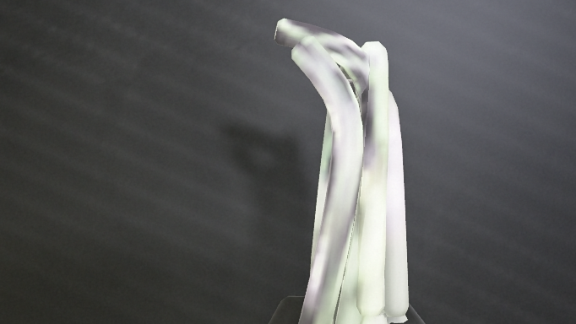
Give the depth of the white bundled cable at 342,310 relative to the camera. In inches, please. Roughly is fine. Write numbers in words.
Four inches.

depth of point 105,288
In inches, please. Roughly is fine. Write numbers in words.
Seven inches.

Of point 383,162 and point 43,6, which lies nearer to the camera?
Point 383,162.

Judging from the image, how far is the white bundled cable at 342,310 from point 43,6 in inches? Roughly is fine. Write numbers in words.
Four inches.

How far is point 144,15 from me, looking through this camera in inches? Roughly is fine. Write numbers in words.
Seven inches.

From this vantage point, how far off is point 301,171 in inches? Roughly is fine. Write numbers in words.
Seven inches.

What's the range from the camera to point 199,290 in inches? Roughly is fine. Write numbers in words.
Seven inches.

